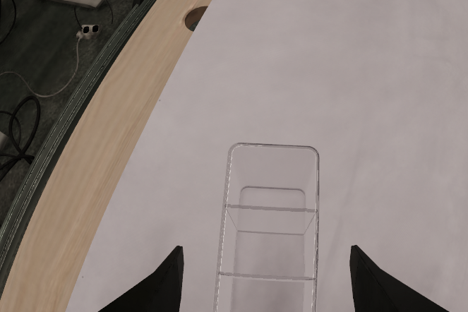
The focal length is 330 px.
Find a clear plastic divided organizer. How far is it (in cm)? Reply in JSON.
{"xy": [250, 296], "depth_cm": 17.3}
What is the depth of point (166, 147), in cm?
32.5
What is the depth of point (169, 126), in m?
0.335
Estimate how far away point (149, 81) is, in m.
0.385
